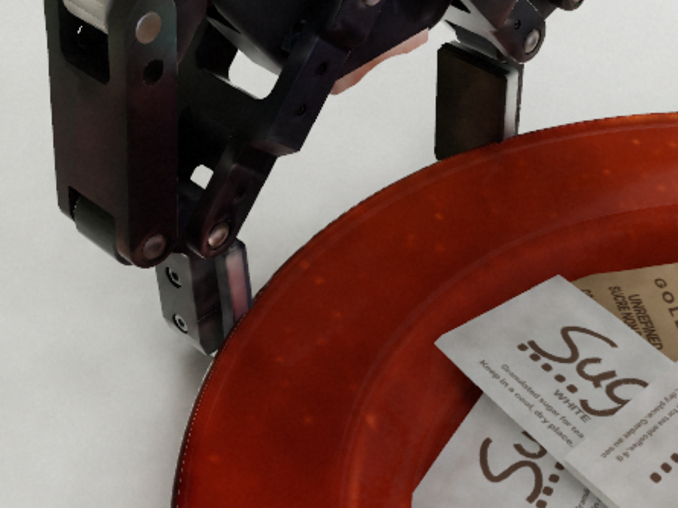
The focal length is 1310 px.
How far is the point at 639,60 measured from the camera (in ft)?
1.353

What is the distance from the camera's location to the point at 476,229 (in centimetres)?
32.1

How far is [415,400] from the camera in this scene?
0.292 meters

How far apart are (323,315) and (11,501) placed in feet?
0.263

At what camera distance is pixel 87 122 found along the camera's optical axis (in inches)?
9.75

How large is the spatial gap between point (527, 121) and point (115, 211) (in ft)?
0.556

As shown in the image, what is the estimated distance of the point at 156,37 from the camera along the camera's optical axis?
0.234 metres

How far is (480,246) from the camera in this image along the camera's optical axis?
1.043 feet

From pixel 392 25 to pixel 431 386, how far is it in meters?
0.080

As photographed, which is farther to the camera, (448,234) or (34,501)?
(448,234)

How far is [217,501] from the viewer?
255mm

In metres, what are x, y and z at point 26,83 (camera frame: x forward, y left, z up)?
(0.401, 0.096, 0.052)

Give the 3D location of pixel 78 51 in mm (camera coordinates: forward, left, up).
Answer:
(247, 49, 38)

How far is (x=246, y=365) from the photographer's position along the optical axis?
283 millimetres

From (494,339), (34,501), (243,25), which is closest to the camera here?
(243,25)

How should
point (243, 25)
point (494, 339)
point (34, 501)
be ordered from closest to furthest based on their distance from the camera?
point (243, 25) → point (34, 501) → point (494, 339)

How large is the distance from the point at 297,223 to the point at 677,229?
0.097 meters

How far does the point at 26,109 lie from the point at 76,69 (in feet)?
0.506

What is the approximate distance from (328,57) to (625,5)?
201mm

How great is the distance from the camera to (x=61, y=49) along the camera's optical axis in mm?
245

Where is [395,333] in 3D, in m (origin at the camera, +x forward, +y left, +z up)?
(0.296, -0.013, -0.018)
